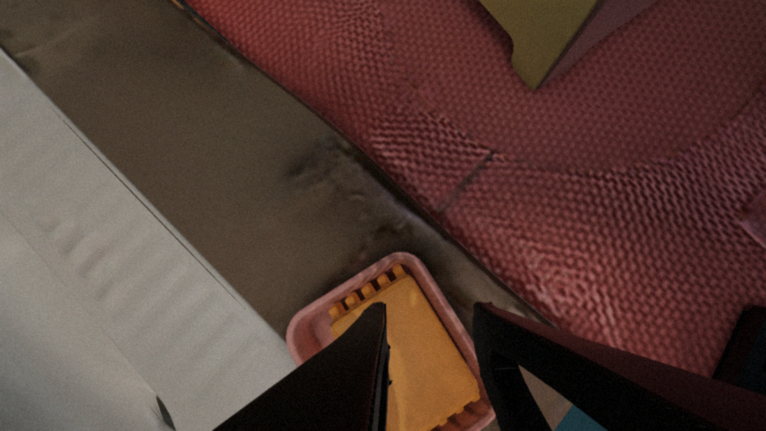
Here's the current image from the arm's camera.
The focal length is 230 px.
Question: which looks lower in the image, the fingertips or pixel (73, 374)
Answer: Pixel (73, 374) is lower in the image.

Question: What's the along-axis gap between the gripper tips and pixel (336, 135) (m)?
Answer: Around 0.157 meters to go.

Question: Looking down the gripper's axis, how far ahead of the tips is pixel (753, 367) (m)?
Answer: Looks like 0.090 meters.

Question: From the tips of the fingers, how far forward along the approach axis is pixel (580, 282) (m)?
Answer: Something like 0.129 meters.

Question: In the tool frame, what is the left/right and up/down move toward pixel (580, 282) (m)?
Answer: The alignment correction needed for pixel (580, 282) in the gripper's frame is 0.165 meters to the right and 0.055 meters down.

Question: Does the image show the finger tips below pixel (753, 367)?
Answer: No.

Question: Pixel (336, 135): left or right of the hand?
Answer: Looks like left.

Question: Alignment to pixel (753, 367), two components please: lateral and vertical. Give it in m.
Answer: Go 0.277 meters to the right and 0.107 meters down.

